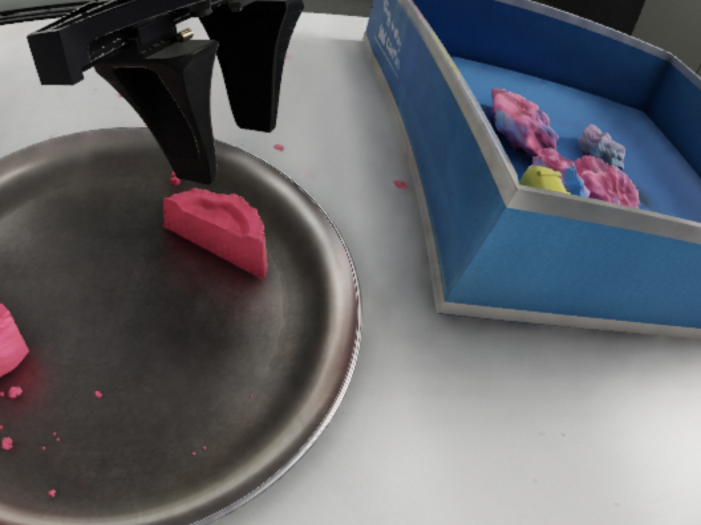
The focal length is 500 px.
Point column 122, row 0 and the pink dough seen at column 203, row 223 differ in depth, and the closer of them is point column 122, row 0.
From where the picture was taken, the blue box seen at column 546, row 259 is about 0.230 m away.
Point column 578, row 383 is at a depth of 0.250 m.
